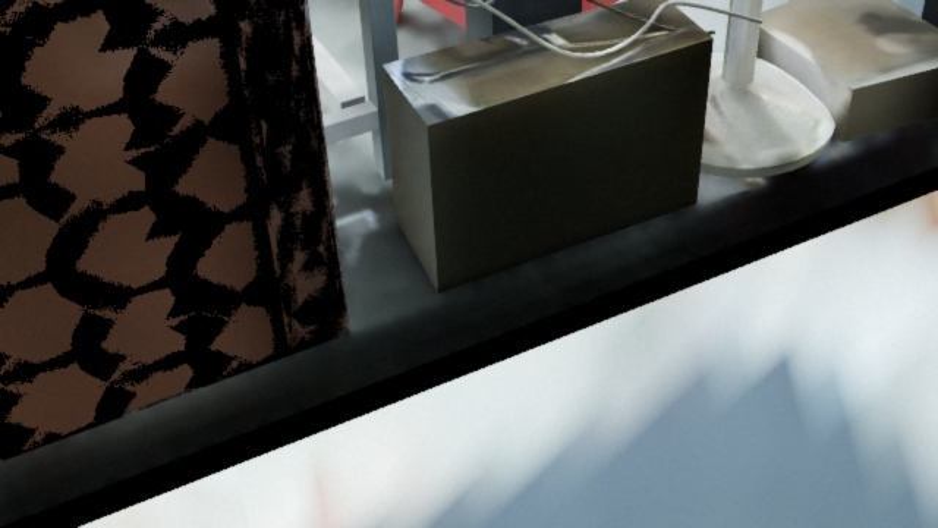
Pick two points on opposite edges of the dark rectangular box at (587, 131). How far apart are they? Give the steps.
True size ≈ 45.4 cm
Edges: (393, 183), (707, 100)
Apparent size = √((707 - 393)² + (183 - 100)²) = 325 px
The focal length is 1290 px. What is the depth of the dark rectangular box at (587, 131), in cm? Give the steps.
Depth = focal length · true size / apparent size = 1290 · 45.4 / 325 = 180.2 cm
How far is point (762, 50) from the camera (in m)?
2.123
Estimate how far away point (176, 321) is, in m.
1.580
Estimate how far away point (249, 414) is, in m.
1.617
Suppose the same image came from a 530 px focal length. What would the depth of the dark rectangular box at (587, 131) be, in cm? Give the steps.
Depth = focal length · true size / apparent size = 530 · 45.4 / 325 = 74.0 cm
